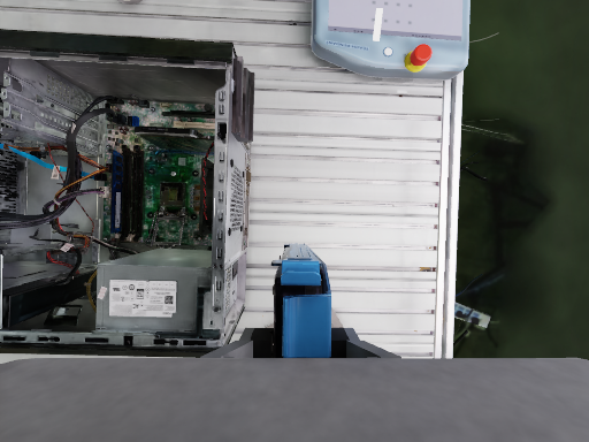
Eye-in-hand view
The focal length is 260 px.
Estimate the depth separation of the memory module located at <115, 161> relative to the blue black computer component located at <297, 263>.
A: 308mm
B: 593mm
A
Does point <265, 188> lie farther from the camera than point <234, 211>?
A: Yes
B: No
A
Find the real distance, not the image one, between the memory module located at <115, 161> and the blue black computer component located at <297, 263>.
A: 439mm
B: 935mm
A
